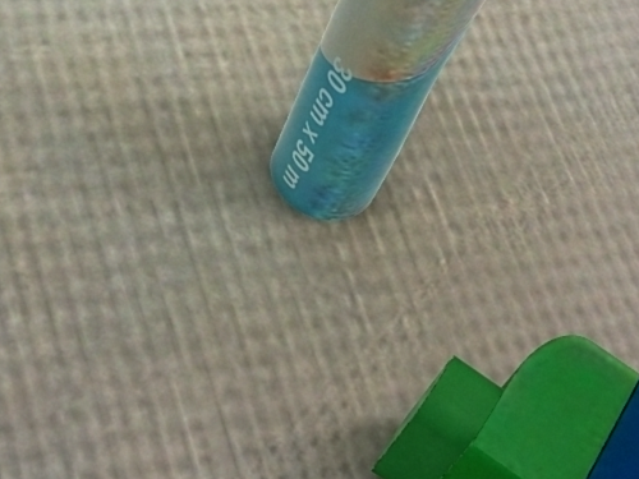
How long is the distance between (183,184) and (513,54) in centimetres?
17.7

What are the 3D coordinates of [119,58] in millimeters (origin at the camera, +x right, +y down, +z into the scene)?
(-81, -73, 597)

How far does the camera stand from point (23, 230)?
1.778 ft

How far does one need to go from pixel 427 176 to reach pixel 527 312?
0.234ft

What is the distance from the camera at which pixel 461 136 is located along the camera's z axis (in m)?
0.62

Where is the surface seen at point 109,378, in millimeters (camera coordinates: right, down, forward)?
(-74, 49, 519)

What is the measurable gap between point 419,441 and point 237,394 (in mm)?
75

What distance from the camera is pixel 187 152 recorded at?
58.0 centimetres

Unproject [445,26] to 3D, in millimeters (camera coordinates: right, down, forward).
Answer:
(42, -71, 482)

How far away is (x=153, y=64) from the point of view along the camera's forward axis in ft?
1.97

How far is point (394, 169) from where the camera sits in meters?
0.60

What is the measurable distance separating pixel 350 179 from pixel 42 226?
11.6 centimetres

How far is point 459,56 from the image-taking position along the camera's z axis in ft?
2.13

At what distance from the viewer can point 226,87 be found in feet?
1.98

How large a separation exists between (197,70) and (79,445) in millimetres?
175

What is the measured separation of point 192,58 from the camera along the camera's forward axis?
1.991ft

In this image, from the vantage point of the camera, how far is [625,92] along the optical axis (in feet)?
2.19
